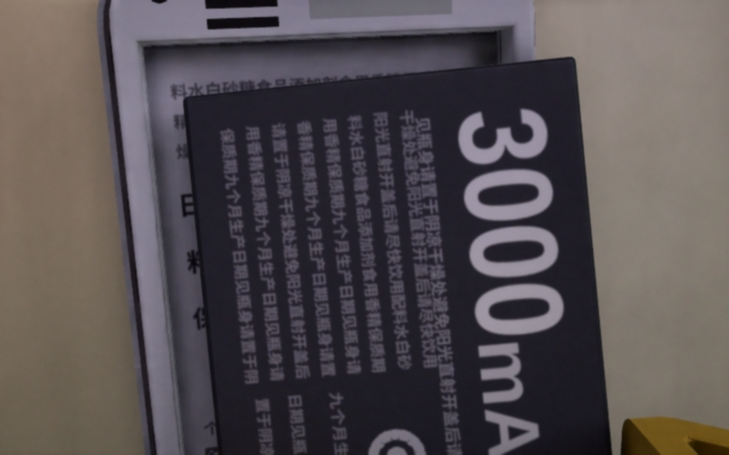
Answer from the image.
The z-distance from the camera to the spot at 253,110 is nine centimetres.
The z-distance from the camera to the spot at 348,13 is ten centimetres.
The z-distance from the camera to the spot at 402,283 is nine centimetres.
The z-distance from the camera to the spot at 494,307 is nine centimetres.
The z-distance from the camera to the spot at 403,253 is nine centimetres.
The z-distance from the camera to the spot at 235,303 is nine centimetres.
